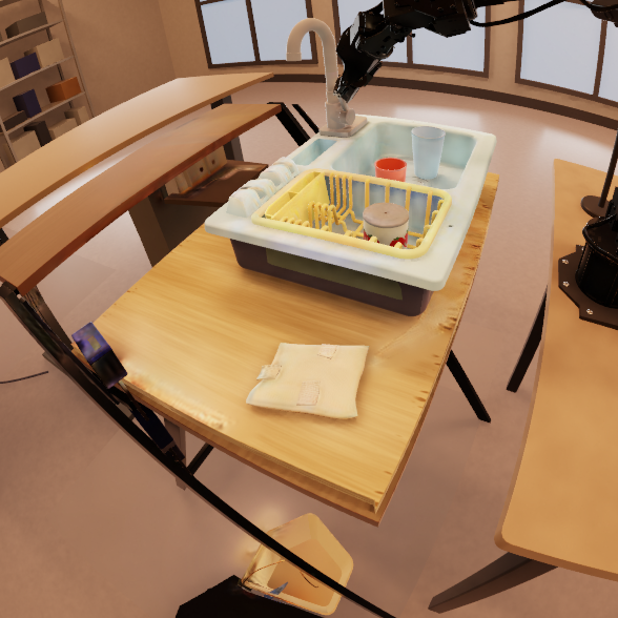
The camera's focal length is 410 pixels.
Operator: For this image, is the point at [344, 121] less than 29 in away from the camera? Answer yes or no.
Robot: Yes
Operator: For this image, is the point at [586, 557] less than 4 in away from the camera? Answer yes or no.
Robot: No
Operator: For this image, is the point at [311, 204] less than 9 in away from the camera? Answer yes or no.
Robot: No
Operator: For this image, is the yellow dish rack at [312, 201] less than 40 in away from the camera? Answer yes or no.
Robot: Yes
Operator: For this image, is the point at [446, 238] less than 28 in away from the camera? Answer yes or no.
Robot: Yes
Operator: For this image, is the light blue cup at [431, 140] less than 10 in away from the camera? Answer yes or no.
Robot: No
